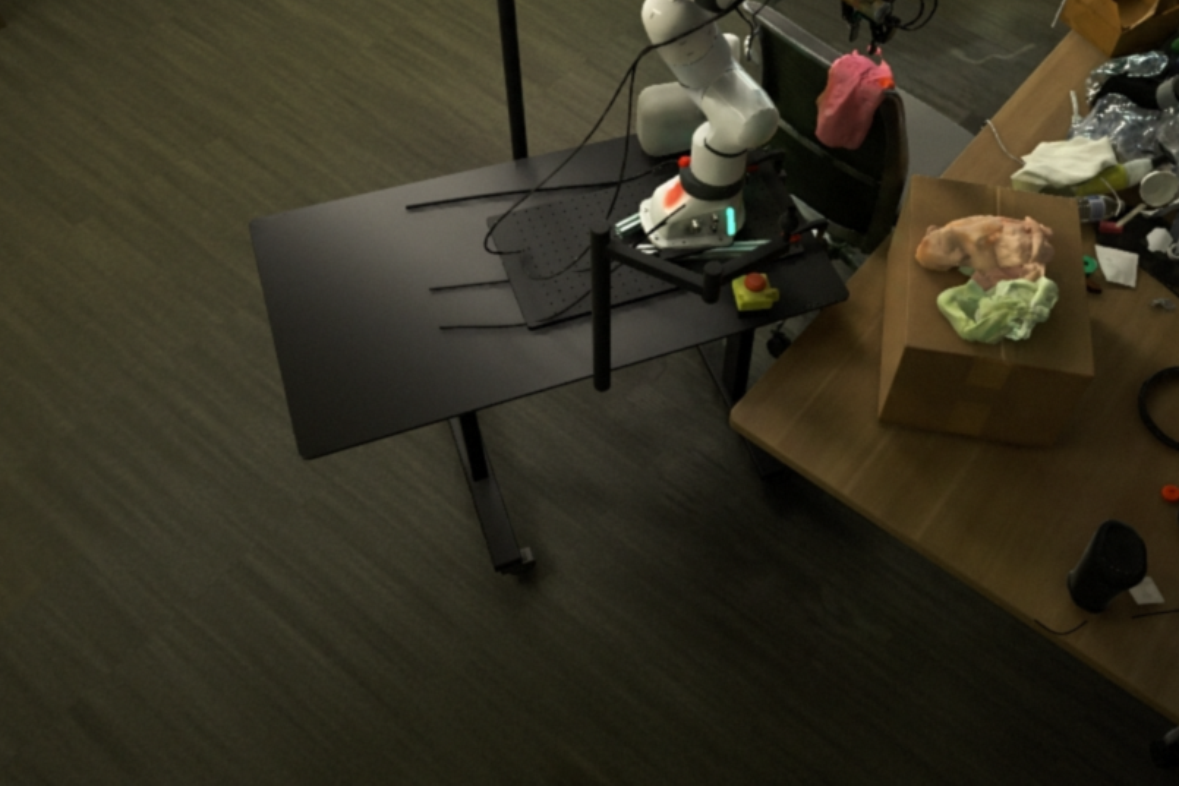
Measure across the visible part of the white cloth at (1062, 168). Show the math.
Real size ≈ 24.8 cm
Edges: (1010, 177), (1115, 160)
Size in the image = √((1115 − 1010)² + (177 − 160)²) = 106 px
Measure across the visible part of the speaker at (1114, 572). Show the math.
Real size ≈ 10.9 cm
Edges: (1083, 552), (1135, 586)
Size in the image = √((1135 − 1083)² + (586 − 552)²) = 62 px
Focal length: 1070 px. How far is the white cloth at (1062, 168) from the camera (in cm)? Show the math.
Distance = focal length × real size / size in the image = 1070 × 24.8 / 106 = 250.3 cm
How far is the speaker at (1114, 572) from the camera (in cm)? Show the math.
Distance = focal length × real size / size in the image = 1070 × 10.9 / 62 = 188.1 cm
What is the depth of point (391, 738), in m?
2.371
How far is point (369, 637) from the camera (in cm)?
250.3
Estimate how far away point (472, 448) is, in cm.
254.3
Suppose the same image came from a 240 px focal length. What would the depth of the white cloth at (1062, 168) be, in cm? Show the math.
Distance = focal length × real size / size in the image = 240 × 24.8 / 106 = 56.2 cm
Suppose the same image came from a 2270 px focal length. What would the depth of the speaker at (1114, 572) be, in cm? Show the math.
Distance = focal length × real size / size in the image = 2270 × 10.9 / 62 = 399.1 cm
